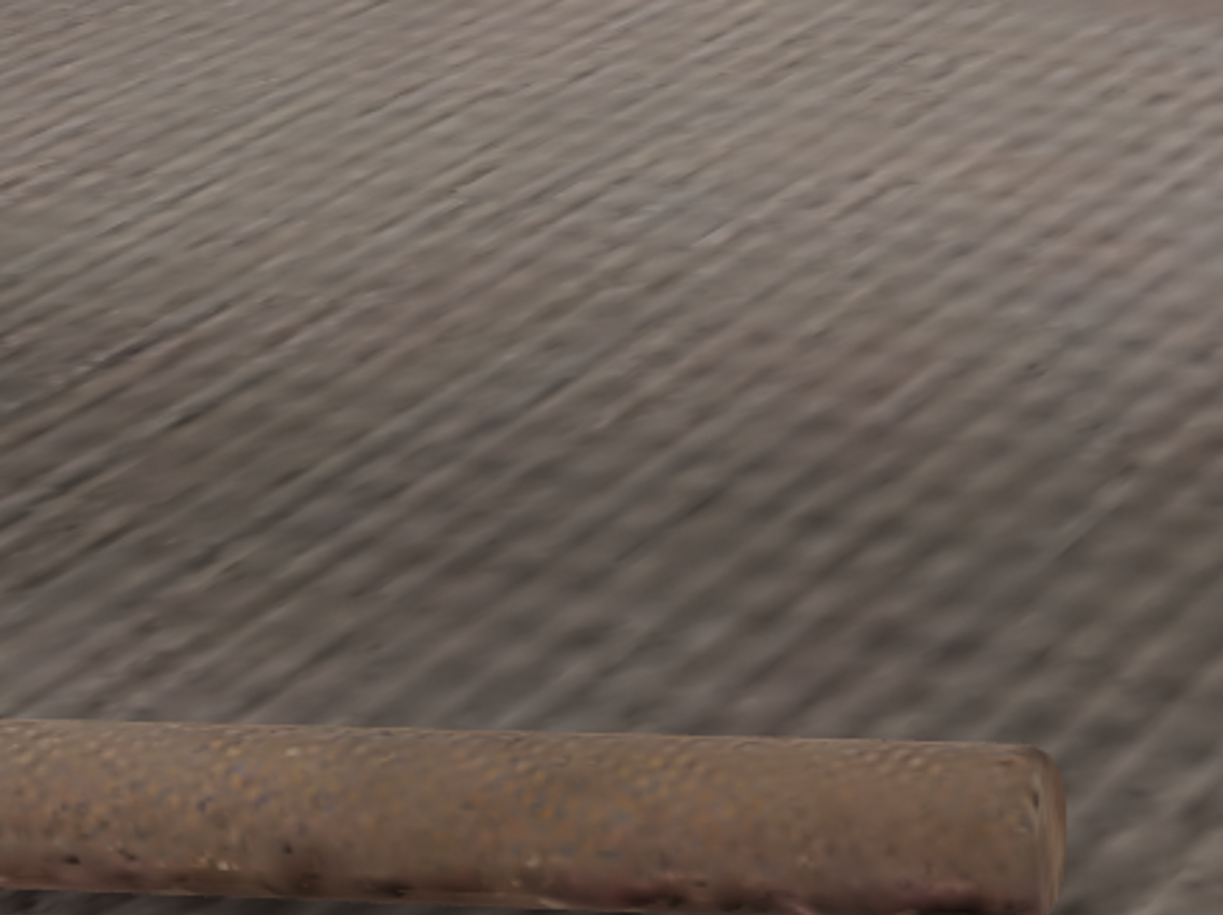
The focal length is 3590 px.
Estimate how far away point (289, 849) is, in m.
0.315
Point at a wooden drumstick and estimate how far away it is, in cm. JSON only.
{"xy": [801, 843], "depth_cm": 30.2}
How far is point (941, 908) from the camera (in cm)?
30.2
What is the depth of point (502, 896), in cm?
31.4
